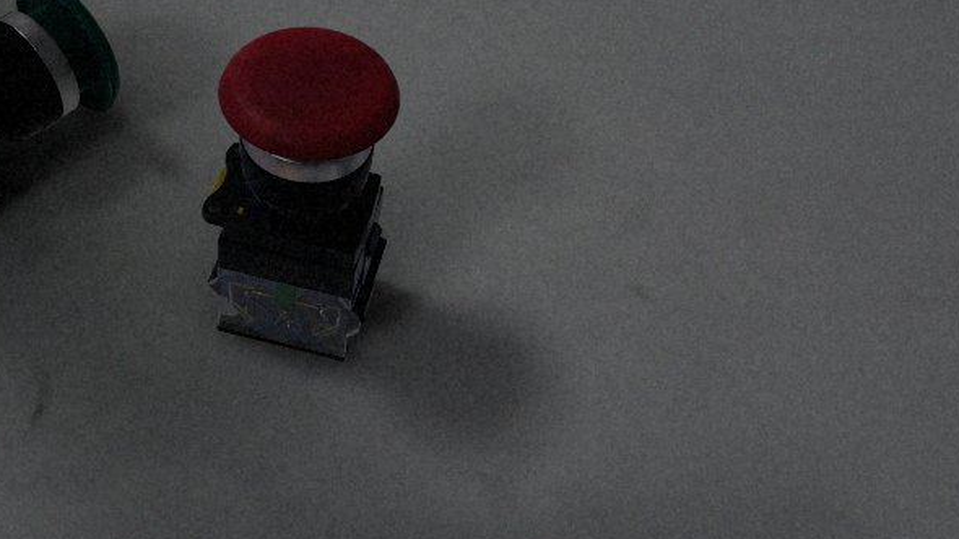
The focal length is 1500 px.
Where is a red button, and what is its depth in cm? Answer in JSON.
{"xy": [312, 172], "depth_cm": 31.8}
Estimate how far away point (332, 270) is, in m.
0.340
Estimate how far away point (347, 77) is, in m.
0.317
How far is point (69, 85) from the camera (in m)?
0.376
